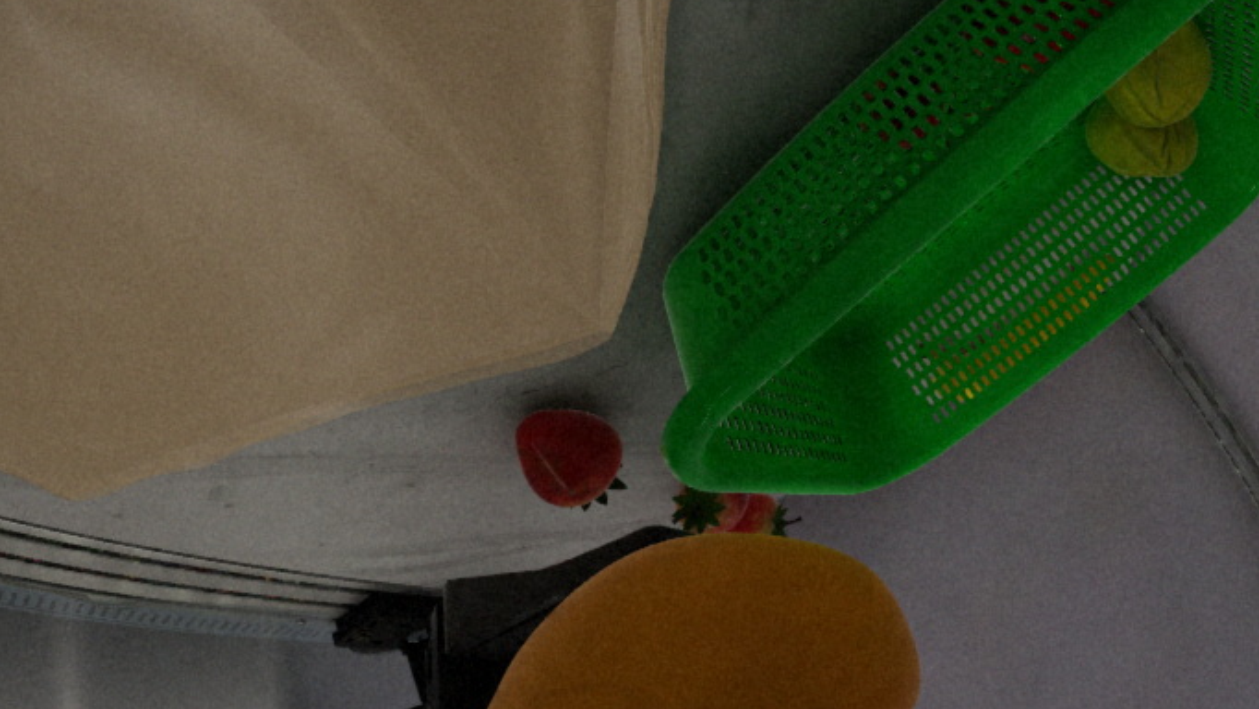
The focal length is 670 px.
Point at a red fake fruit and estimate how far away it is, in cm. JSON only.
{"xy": [575, 456], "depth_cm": 37.6}
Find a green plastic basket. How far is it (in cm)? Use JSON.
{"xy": [807, 327], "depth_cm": 22.4}
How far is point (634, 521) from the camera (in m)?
0.61
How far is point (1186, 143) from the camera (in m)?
0.29
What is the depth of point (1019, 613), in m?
0.66
